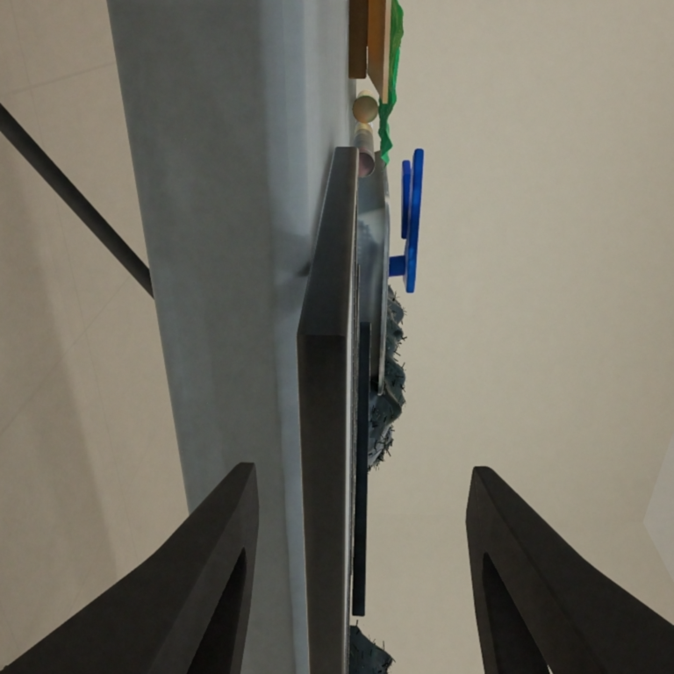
Looking at this photo, would you say the thick wooden stick at (364, 112) is nearer to the camera than pixel (225, 179)? Return a boolean.
false

Q: distance between pixel (137, 133) and the thick wooden stick at (364, 112), in inches?
18.5

In this photo, does the tan rectangular board at (359, 21) lie less than 37 inches from the point the shot was taken from? Return a boolean.
true

Estimate the camera's range to the black-framed rectangular panel at (331, 516). I need it in inches.
5.6

